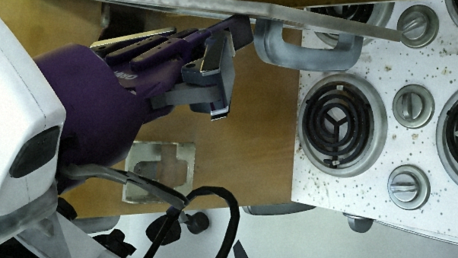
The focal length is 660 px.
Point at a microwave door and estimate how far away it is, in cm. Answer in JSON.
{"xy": [291, 54], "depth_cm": 47.3}
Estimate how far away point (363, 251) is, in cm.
146.9
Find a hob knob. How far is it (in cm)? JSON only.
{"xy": [401, 190], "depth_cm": 76.1}
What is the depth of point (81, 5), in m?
0.688
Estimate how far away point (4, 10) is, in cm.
63.3
